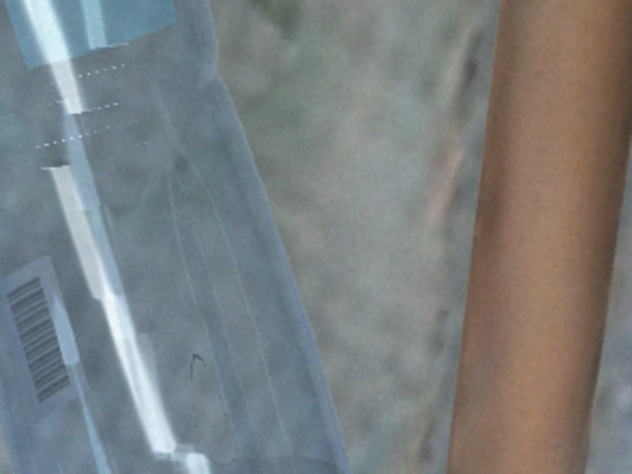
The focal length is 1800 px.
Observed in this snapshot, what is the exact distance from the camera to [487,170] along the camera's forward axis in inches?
13.67

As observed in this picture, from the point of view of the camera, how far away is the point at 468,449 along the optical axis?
364 millimetres

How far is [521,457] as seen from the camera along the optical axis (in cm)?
35.9

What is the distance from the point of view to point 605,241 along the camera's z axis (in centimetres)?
34.7

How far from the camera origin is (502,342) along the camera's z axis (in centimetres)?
35.2

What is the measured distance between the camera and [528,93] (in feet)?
1.10

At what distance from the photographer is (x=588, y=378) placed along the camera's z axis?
0.36 metres

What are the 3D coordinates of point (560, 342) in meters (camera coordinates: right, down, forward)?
(0.048, 0.021, 0.350)

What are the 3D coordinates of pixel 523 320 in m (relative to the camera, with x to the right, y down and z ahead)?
(0.040, 0.016, 0.349)

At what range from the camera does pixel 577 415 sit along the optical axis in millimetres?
359

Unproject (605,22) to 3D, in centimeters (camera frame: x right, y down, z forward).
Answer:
(5.3, -3.9, 32.8)

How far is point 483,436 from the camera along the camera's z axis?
0.36 m
